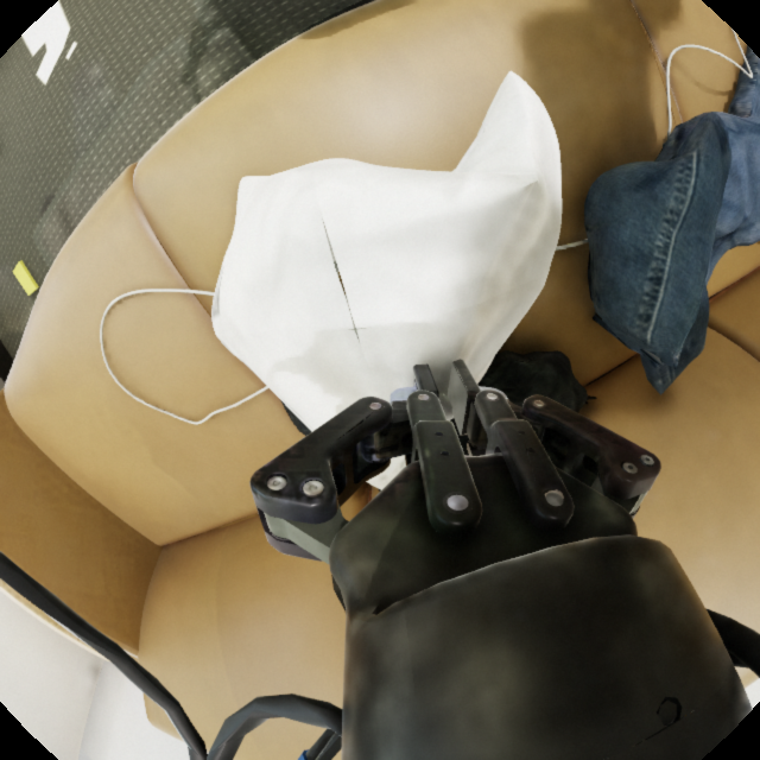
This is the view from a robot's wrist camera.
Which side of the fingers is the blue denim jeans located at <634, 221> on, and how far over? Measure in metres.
0.166 m right to line up with the blue denim jeans located at <634, 221>.
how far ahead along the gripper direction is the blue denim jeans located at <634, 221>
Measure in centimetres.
6.9 cm along the approach axis.
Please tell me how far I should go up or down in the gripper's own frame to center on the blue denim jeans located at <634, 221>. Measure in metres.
The TCP, moving up or down in the tool frame to center on the blue denim jeans located at <634, 221>, needs to go 0.097 m up.
